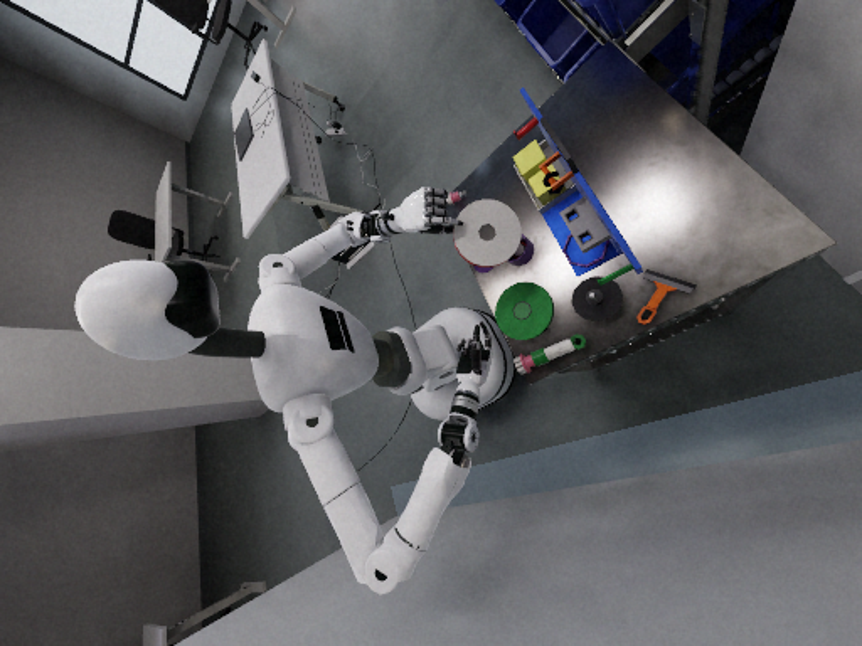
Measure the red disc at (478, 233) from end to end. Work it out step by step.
Physical size: about 14.1 cm
Edges: (453, 233), (521, 233)
Size in pixels = 521 - 453 = 68 px
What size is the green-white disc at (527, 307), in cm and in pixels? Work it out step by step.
Physical size: about 13.8 cm
Edges: (503, 332), (545, 290)
Size in pixels = sqrt((545 - 503)^2 + (332 - 290)^2) = 59 px
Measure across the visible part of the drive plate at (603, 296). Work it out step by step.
Physical size: about 9.1 cm
Edges: (589, 278), (605, 319)
Size in pixels = sqrt((605 - 589)^2 + (319 - 278)^2) = 44 px
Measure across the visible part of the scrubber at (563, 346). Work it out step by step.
Physical size: about 11.5 cm
Edges: (533, 359), (585, 338)
Size in pixels = sqrt((585 - 533)^2 + (359 - 338)^2) = 56 px
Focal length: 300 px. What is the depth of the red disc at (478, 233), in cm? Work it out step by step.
Depth = focal length * physical size / size in pixels = 300 * 14.1 / 68 = 62.2 cm
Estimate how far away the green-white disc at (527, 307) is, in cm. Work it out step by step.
Depth = focal length * physical size / size in pixels = 300 * 13.8 / 59 = 70.2 cm
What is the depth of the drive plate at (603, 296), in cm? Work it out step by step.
Depth = focal length * physical size / size in pixels = 300 * 9.1 / 44 = 62.0 cm
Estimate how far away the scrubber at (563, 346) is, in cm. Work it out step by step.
Depth = focal length * physical size / size in pixels = 300 * 11.5 / 56 = 61.6 cm
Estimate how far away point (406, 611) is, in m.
0.748
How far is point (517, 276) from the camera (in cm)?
74.8
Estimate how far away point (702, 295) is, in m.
0.530
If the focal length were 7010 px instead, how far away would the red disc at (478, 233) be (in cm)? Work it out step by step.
Depth = focal length * physical size / size in pixels = 7010 * 14.1 / 68 = 1453.5 cm
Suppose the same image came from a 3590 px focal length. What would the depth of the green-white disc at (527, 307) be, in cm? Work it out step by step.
Depth = focal length * physical size / size in pixels = 3590 * 13.8 / 59 = 839.7 cm
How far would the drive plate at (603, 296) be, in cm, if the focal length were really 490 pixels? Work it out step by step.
Depth = focal length * physical size / size in pixels = 490 * 9.1 / 44 = 101.3 cm
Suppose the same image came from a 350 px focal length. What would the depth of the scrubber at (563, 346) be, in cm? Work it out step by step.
Depth = focal length * physical size / size in pixels = 350 * 11.5 / 56 = 71.9 cm
